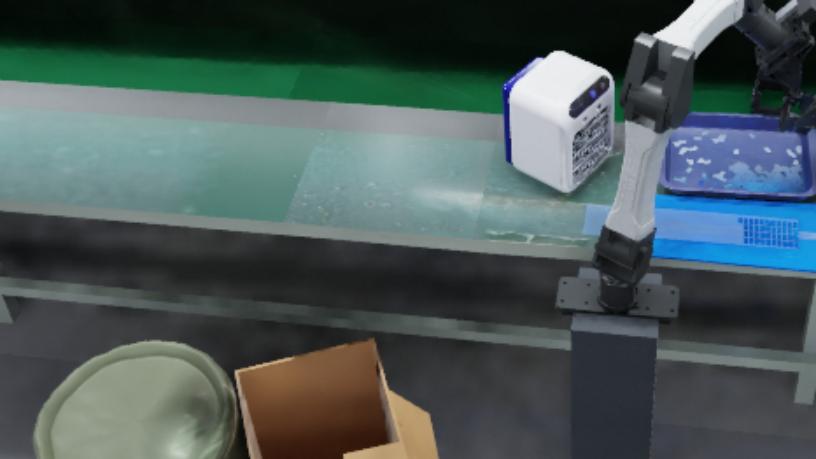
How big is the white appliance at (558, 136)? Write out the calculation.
True span ≈ 25.1 cm
Endpoints: (558, 51), (558, 190)
Span in pixels = 190 - 51 = 139 px
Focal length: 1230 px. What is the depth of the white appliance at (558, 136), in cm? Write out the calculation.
Distance from the camera = focal length × true span / span in pixels = 1230 × 25.1 / 139 = 222.1 cm
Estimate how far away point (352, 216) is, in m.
2.234
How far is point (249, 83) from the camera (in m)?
2.580
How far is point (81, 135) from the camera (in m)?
2.452
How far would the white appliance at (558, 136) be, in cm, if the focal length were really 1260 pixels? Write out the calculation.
Distance from the camera = focal length × true span / span in pixels = 1260 × 25.1 / 139 = 227.5 cm
